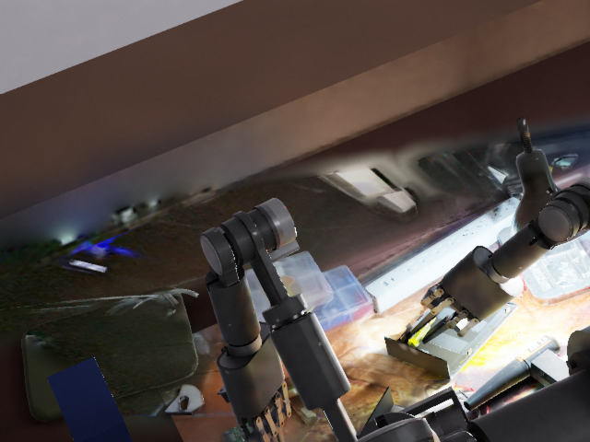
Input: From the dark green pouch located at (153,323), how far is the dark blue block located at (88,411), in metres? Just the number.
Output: 0.40
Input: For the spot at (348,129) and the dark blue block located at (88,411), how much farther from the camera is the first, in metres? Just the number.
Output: 0.74
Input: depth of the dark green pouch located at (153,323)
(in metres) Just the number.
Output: 2.41
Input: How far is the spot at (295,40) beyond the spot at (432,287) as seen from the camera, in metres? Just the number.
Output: 0.66
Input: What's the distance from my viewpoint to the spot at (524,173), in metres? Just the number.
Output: 2.14
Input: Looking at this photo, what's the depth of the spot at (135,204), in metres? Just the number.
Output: 2.68
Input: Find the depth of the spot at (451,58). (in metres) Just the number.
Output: 2.77
